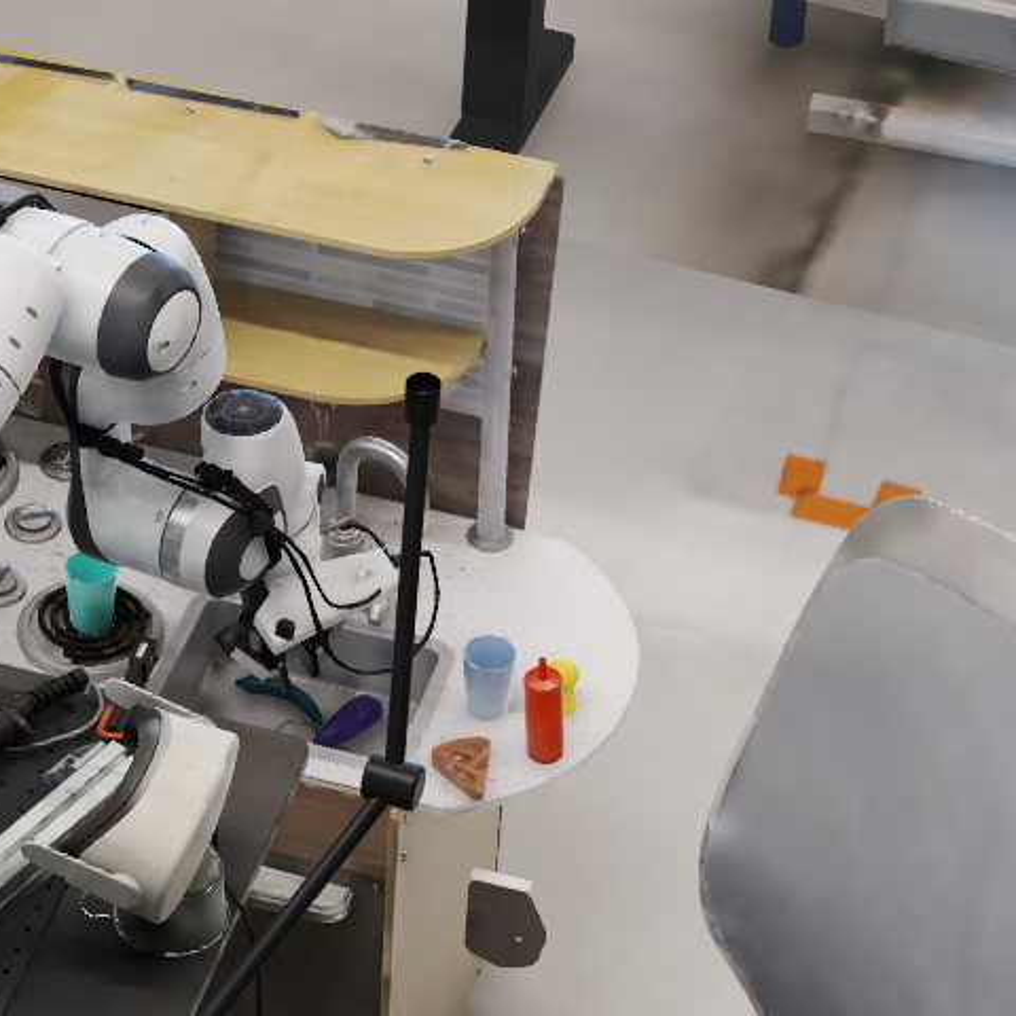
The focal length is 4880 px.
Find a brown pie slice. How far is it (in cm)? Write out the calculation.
Position in the image: (470, 760)
Opposite edges: (434, 768), (488, 768)
Span in pixels = 488 − 434 = 54 px
Physical span ≈ 4.9 cm
Depth = focal length × physical span / span in pixels = 4880 × 4.9 / 54 = 442.8 cm
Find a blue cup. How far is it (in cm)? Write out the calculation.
Position in the image: (487, 655)
Opposite edges: (490, 635), (490, 719)
Span in pixels = 719 − 635 = 84 px
Physical span ≈ 7.6 cm
Depth = focal length × physical span / span in pixels = 4880 × 7.6 / 84 = 441.5 cm
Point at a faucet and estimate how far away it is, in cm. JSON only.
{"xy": [390, 460], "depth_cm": 437.8}
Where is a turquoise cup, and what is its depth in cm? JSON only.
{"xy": [89, 581], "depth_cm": 445.7}
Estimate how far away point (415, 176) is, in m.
4.312
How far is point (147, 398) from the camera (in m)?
4.006
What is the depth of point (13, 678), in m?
4.208
